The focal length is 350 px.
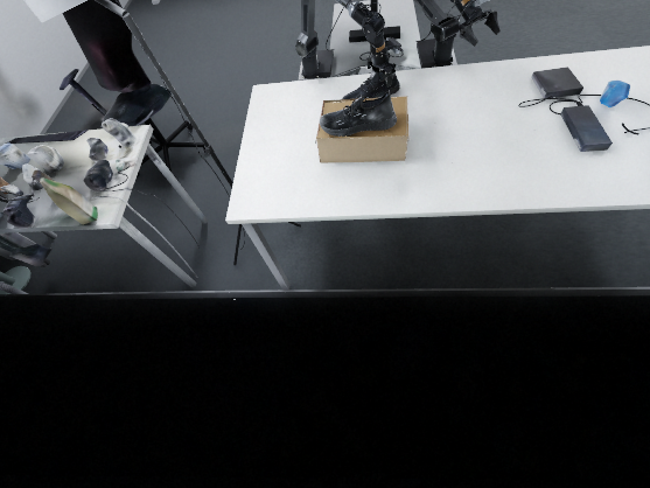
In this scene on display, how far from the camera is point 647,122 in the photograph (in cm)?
121.4

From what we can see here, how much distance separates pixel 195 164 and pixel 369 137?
1746 millimetres

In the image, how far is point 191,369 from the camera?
176.7cm

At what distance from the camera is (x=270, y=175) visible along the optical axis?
1.339 meters

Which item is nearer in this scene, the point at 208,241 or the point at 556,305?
the point at 556,305

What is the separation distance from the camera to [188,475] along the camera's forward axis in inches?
60.40

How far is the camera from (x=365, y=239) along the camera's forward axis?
200.2cm

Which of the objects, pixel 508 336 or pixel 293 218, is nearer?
pixel 293 218

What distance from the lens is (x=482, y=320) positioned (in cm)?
168.7

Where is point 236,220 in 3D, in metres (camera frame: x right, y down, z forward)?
(-0.323, -0.088, 1.253)

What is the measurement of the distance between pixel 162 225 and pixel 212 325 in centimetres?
82.8

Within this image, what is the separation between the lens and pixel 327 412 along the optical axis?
158.1 cm

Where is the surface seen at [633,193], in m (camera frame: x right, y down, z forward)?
(0.960, -0.159, 1.084)

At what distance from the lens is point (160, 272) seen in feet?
6.856

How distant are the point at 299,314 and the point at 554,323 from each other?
4.015 feet

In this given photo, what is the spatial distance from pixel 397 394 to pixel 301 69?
159.1cm

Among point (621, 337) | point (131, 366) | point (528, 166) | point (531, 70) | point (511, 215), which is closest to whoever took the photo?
point (528, 166)
